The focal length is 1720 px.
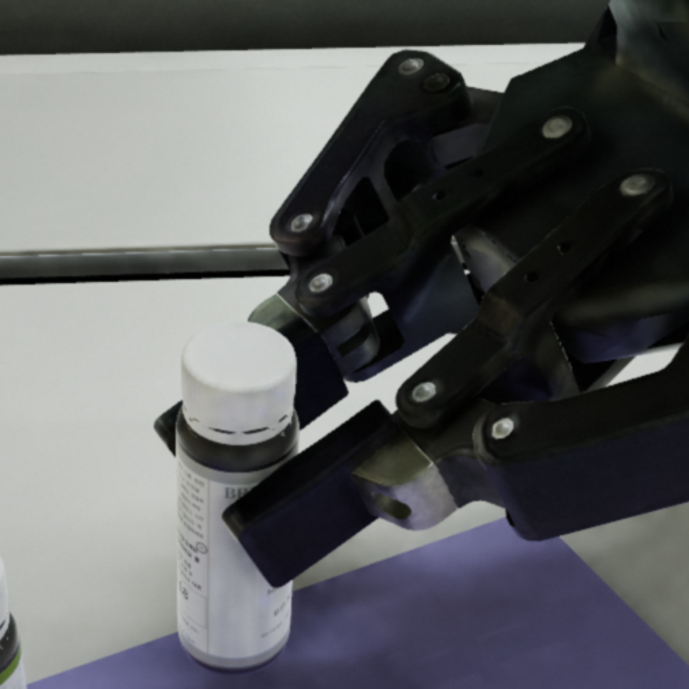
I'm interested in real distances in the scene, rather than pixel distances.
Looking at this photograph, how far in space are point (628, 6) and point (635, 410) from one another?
0.09 metres

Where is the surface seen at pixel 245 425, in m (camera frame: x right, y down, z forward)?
(-0.018, 0.015, 0.315)

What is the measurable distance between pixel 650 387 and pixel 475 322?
3.9 cm

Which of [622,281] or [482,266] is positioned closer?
[622,281]

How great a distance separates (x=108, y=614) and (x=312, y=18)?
35.0 centimetres

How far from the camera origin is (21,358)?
0.51m

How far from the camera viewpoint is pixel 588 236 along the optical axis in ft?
1.07

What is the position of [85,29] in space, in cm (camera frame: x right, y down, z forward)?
(-10.5, -12.8, 69.8)

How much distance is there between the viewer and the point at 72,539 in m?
0.44

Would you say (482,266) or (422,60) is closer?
(482,266)

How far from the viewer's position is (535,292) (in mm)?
322

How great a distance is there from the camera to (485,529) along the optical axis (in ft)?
1.46

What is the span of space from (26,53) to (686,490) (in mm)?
455

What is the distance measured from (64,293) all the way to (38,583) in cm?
13.5

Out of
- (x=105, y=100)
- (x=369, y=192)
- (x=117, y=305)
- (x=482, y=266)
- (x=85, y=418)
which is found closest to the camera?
(x=482, y=266)

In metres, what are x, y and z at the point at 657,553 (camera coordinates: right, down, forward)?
(0.081, 0.054, 0.441)

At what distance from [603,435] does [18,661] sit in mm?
118

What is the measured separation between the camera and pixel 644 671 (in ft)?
1.32

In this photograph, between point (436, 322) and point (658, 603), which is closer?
point (436, 322)

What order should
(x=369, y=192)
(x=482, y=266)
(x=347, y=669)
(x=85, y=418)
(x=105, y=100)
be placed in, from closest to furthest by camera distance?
1. (x=482, y=266)
2. (x=369, y=192)
3. (x=347, y=669)
4. (x=85, y=418)
5. (x=105, y=100)

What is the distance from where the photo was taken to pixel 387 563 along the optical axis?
0.43m

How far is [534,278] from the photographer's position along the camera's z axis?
32.7 centimetres

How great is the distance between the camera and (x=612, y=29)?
14.44 inches
